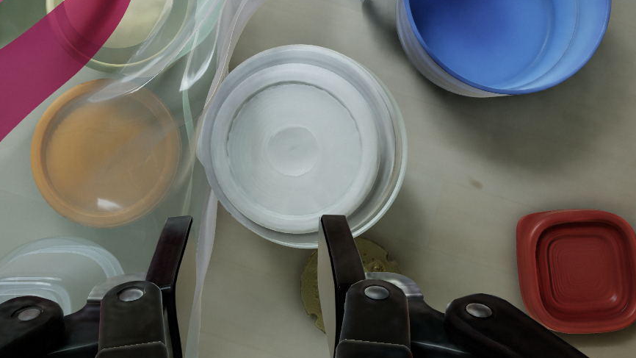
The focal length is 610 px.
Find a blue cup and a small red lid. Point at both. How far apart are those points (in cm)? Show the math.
Blue cup: at (532, 20), depth ≈ 36.4 cm
Small red lid: at (581, 261), depth ≈ 34.7 cm
Difference across the image ≈ 14.0 cm
Depth difference = 36.4 - 34.7 = 1.7 cm
Total distance = √(difference across the image² + depth difference²) = √(14.0² + 1.7²) = 14.1 cm
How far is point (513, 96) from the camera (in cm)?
36.3
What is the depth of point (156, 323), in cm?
11.0
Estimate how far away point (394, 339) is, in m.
0.106
